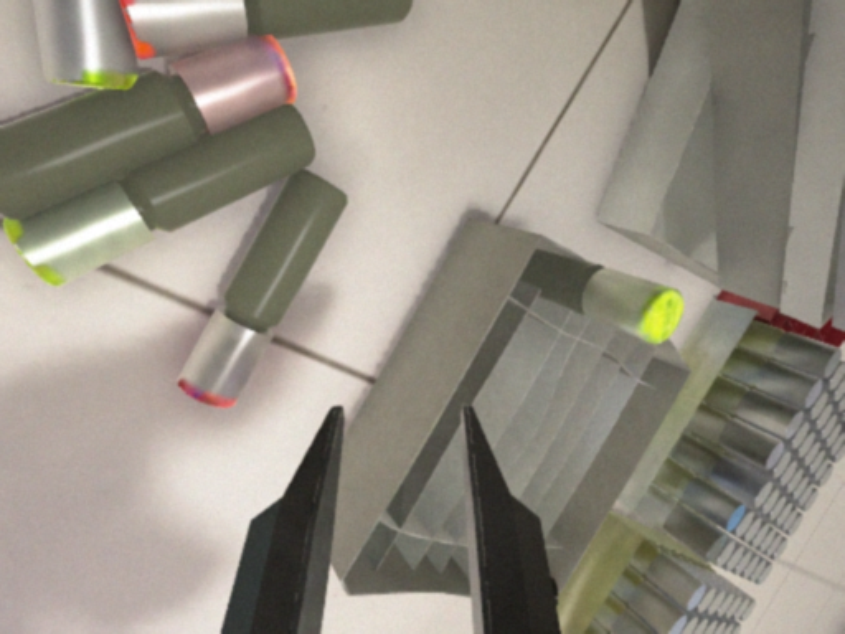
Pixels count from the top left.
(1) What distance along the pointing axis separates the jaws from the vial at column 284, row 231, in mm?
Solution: Still 50 millimeters.
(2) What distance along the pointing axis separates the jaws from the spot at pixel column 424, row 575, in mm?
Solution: Still 11 millimeters.
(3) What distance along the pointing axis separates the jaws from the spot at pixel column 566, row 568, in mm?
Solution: Still 37 millimeters.
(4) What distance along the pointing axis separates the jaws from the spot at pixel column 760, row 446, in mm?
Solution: Still 89 millimeters.
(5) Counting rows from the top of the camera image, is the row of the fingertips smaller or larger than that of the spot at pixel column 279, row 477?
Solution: The row number is smaller for the fingertips.
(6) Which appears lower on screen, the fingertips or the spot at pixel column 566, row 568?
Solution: In the frame, the spot at pixel column 566, row 568 appears lower than the fingertips.
